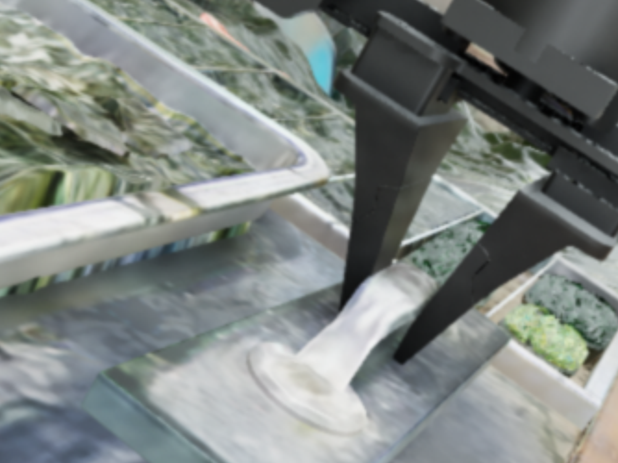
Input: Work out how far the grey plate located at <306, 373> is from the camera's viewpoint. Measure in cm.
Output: Around 26.9 cm.
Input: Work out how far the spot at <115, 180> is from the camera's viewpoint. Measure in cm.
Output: Around 34.1 cm.
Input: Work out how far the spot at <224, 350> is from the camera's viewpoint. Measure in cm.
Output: Around 26.7 cm.
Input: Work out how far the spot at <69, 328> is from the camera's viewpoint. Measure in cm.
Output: Around 31.7 cm.
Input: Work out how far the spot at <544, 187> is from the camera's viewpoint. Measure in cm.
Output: Around 28.9 cm.
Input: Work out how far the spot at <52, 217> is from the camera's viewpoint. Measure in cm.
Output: Around 28.8 cm.
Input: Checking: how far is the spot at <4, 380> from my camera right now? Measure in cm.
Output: Estimated at 27.9 cm.
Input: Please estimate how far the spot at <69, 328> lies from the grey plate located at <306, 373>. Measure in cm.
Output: Roughly 8.4 cm.
